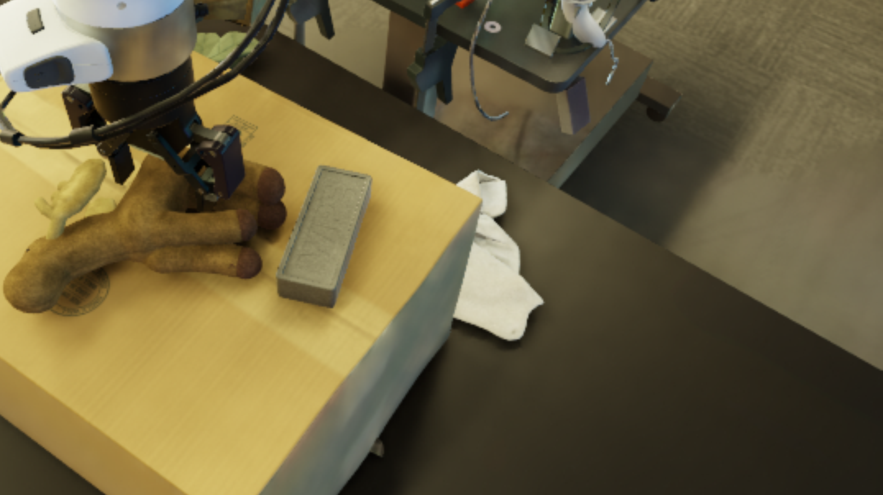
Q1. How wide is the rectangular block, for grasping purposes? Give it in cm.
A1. 5.2 cm

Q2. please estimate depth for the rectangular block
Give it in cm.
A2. 68.3 cm

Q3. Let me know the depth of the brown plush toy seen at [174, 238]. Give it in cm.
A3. 66.3 cm

